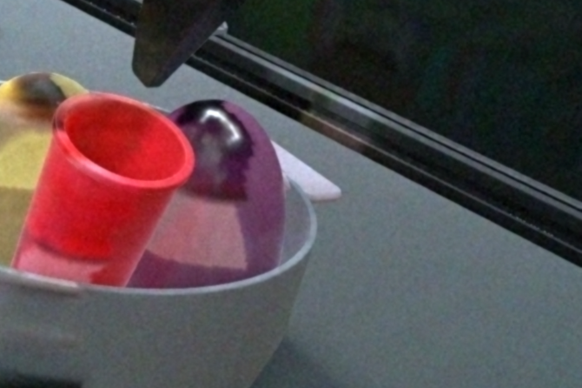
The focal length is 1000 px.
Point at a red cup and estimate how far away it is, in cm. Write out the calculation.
Pixel: (103, 194)
Endpoints: (40, 174), (165, 210)
Span in the image = sqrt((165 - 40)^2 + (210 - 174)^2) = 130 px
Actual span: about 2.6 cm
Distance from the camera = focal length * actual span / span in the image = 1000 * 2.6 / 130 = 20.0 cm
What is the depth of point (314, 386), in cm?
28.2
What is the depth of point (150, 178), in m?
0.211
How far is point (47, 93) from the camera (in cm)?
25.9
